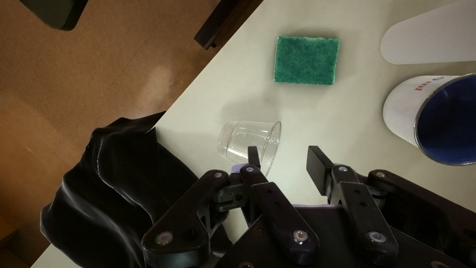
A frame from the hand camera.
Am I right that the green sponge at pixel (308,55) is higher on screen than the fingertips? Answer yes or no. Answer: Yes.
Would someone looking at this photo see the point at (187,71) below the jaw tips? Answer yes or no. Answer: No.
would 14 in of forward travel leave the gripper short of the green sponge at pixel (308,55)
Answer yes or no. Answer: no
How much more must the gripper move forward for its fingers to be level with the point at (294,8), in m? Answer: 0.174 m ahead.
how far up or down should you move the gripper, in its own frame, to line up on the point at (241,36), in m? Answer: The up/down offset of the point at (241,36) from the tool axis, in the end effector's frame, is 0.107 m up.
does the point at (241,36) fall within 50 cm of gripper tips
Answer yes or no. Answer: yes
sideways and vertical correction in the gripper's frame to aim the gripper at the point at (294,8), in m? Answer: Go 0.040 m to the right and 0.141 m up.
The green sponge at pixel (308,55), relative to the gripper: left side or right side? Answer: From what I can see, right.
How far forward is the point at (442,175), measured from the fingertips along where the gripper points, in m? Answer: Close to 0.128 m.
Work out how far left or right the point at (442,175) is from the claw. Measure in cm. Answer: 27.4 cm to the right.
